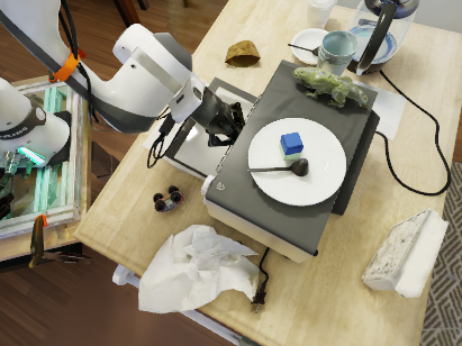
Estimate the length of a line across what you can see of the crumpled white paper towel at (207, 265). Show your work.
Actual span ≈ 23.1 cm
Edge pixels: (145, 272), (249, 261)
Span in pixels = √((249 - 145)² + (272 - 261)²) = 105 px
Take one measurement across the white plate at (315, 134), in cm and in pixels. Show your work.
Actual span ≈ 17.3 cm
Edge pixels: (248, 161), (345, 161)
Span in pixels = 345 - 248 = 97 px
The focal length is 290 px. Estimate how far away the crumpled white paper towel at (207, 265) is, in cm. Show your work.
Depth = focal length · actual span / span in pixels = 290 · 23.1 / 105 = 63.8 cm
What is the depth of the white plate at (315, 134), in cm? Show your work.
Depth = focal length · actual span / span in pixels = 290 · 17.3 / 97 = 51.7 cm
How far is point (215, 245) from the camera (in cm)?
60.5
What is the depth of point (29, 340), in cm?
142.1
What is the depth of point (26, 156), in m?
0.782
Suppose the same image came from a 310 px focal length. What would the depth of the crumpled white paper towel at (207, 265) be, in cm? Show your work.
Depth = focal length · actual span / span in pixels = 310 · 23.1 / 105 = 68.2 cm
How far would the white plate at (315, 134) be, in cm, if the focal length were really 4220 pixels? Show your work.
Depth = focal length · actual span / span in pixels = 4220 · 17.3 / 97 = 752.6 cm
